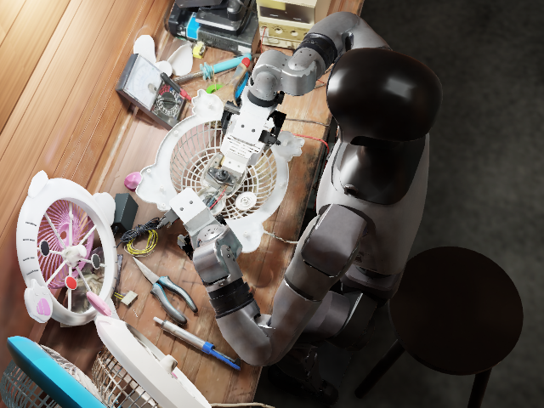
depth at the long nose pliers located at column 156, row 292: 1.32 m
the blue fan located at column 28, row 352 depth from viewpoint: 1.02 m
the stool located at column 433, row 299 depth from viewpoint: 1.60 m
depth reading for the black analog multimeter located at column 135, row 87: 1.42 m
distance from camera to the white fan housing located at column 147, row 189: 1.31 m
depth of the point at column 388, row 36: 2.50 m
